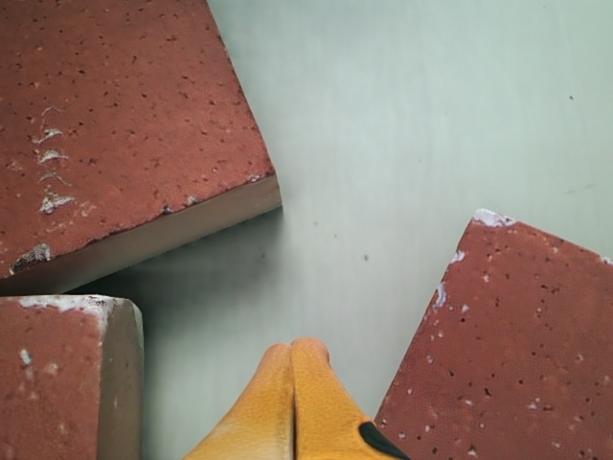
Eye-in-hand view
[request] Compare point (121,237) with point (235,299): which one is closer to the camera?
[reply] Point (121,237).
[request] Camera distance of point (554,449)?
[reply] 145 mm.
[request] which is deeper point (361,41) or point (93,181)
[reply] Point (361,41).
